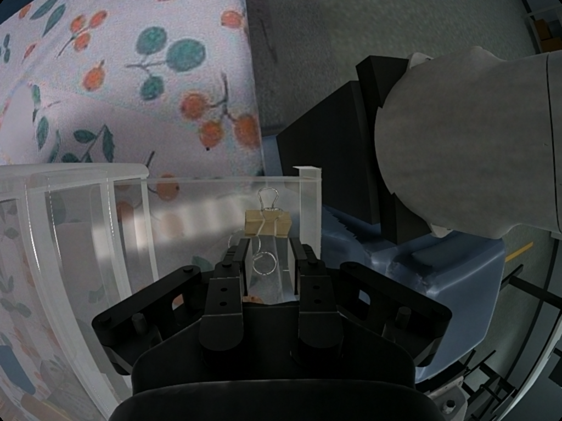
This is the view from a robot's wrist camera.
The yellow binder clip seen at (260, 223) and the spot at pixel (462, 89) are 16.7 cm apart.
A straight line from the spot at pixel (79, 31) to the spot at pixel (462, 208) would be 37.8 cm long.
The segment joining the spot at pixel (223, 171) and the spot at pixel (358, 107) has a length of 13.5 cm.
